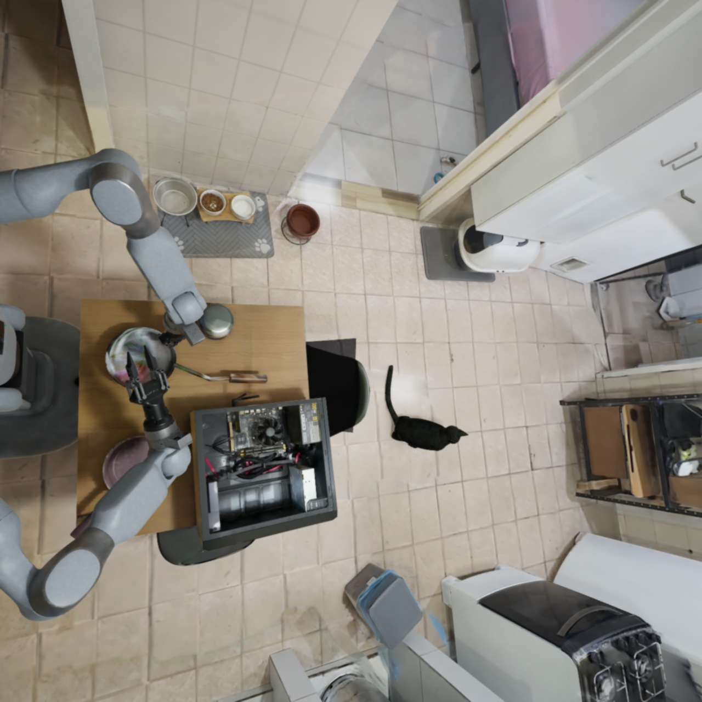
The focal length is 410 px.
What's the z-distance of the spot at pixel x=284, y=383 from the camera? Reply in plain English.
Looks like 1.53 m.
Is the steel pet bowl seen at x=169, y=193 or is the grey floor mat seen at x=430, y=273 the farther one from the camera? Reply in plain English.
The grey floor mat sits farther back.
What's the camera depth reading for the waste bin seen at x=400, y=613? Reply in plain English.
It's about 2.02 m away.
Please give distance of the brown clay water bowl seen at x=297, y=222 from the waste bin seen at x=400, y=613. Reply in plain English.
It comes to 2.12 m.
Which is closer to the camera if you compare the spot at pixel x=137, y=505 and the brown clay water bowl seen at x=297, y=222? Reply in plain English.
That would be the spot at pixel x=137, y=505.
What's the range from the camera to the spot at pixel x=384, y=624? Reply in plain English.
That's 1.97 m.
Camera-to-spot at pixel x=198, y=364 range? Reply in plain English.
The camera is 1.42 m from the spot at pixel x=198, y=364.
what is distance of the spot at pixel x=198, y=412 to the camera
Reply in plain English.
Its depth is about 1.21 m.
